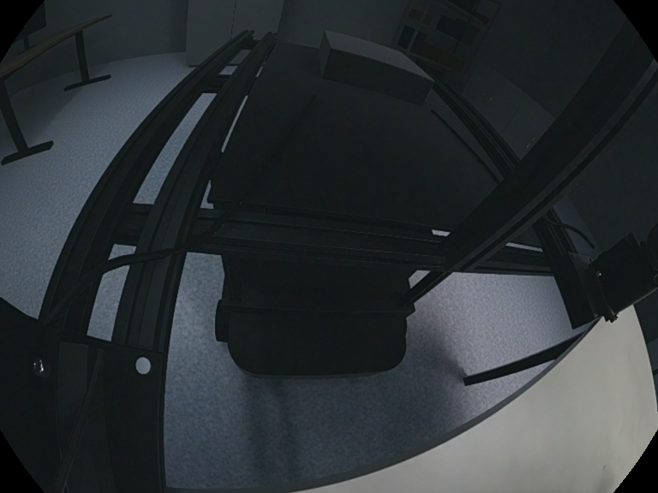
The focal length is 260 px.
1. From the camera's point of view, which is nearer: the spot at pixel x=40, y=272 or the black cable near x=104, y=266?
the black cable near x=104, y=266
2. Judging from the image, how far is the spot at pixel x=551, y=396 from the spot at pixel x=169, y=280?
34 cm
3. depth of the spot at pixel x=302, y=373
63 cm
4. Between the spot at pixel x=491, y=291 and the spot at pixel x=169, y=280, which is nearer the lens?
the spot at pixel x=169, y=280
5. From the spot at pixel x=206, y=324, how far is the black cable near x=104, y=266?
81 cm
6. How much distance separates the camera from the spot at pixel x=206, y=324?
81 cm
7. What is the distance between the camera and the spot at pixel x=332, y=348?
69 cm
